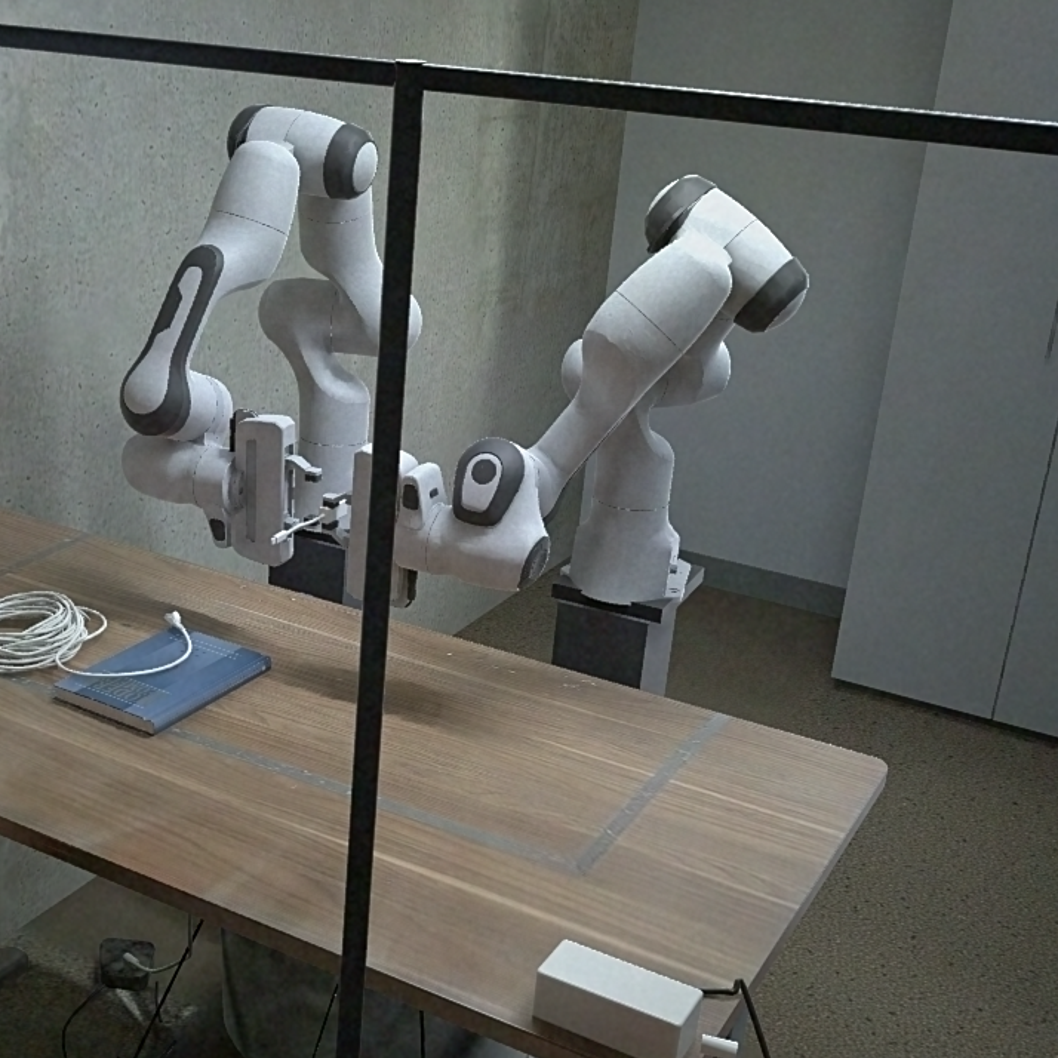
For the white power box, is its width over 0.2 meters? Return JSON.
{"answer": false}
From this vantage point, how far off is the white power box, in metres? No need to be exact. Return JSON.
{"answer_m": 1.4}
Work out how far the blue book at (172, 688) is from the camera's viewpoint. Use metres. No need to be exact. Return JSON.
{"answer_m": 2.0}
Estimate the camera's range to the floor socket. Use metres. No need to be exact. Return JSON.
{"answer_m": 2.8}
